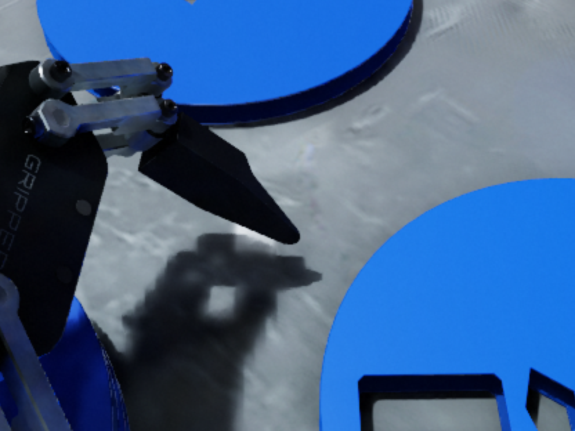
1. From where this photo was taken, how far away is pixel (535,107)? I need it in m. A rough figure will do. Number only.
0.34
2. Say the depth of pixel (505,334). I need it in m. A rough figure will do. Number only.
0.26
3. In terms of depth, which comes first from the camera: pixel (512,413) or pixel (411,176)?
pixel (512,413)
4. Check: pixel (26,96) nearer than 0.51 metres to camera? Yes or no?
yes
